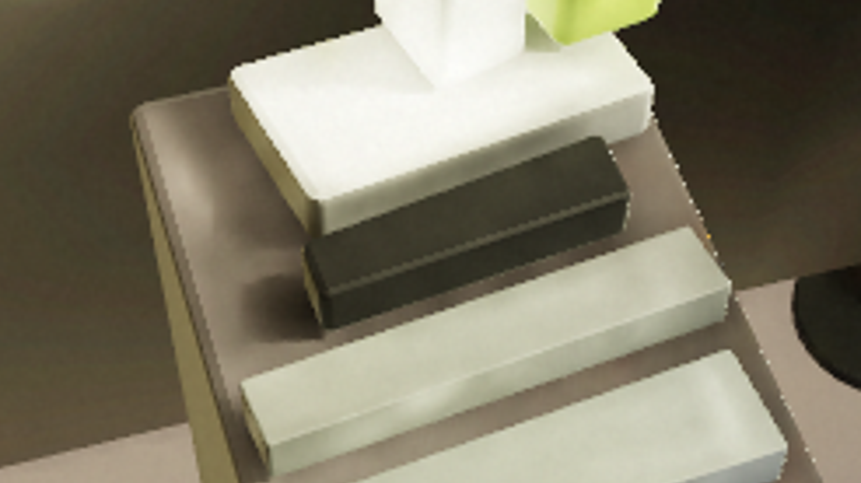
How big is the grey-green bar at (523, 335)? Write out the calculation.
Real size ≈ 16.6 cm
Endpoints: (252, 431), (717, 268)
Size in the image = √((717 - 252)² + (431 - 268)²) = 493 px
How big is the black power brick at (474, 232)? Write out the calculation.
Real size ≈ 11.7 cm
Endpoints: (308, 294), (622, 178)
Size in the image = √((622 - 308)² + (294 - 178)²) = 335 px
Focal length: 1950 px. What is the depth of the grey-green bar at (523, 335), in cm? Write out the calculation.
Depth = focal length · real size / size in the image = 1950 · 16.6 / 493 = 65.7 cm
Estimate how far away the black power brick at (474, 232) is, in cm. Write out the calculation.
Depth = focal length · real size / size in the image = 1950 · 11.7 / 335 = 68.1 cm
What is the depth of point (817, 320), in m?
1.34
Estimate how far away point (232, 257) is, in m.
0.68
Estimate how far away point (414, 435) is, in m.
0.65
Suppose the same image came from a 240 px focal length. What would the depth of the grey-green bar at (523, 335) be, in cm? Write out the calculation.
Depth = focal length · real size / size in the image = 240 · 16.6 / 493 = 8.1 cm
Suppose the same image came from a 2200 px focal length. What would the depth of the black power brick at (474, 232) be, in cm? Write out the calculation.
Depth = focal length · real size / size in the image = 2200 · 11.7 / 335 = 76.8 cm
